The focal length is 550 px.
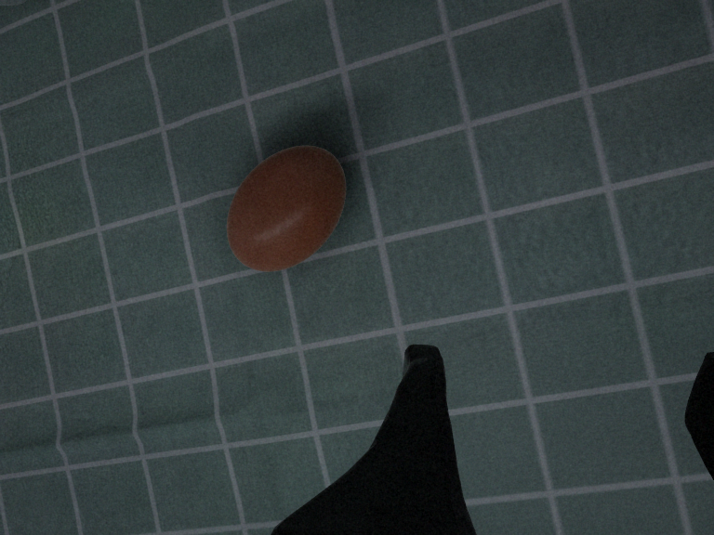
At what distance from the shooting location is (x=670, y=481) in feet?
0.711

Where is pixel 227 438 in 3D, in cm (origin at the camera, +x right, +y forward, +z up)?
(-6.1, 26.2, -8.1)

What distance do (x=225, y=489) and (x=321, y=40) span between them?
0.214 m

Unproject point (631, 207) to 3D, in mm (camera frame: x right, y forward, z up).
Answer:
(108, 218, 24)

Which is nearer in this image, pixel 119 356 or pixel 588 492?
pixel 588 492

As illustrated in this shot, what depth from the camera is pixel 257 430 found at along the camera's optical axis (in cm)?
25.7

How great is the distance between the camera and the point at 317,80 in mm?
249

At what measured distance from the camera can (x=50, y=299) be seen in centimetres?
28.9

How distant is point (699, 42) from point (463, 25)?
9.0 centimetres

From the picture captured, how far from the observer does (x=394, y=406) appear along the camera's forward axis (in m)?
0.089

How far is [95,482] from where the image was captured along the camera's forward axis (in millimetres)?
284

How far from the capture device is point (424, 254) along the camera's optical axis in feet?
0.783

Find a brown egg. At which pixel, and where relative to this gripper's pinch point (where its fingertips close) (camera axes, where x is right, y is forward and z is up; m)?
(291, 230), offset (-0.071, 0.092, 0.039)

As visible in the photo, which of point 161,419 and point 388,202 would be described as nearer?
point 388,202

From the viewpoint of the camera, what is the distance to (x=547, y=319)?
227 millimetres

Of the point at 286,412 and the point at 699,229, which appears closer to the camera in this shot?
the point at 699,229

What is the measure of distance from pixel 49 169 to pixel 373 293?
183 mm

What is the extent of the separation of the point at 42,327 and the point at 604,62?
296 mm
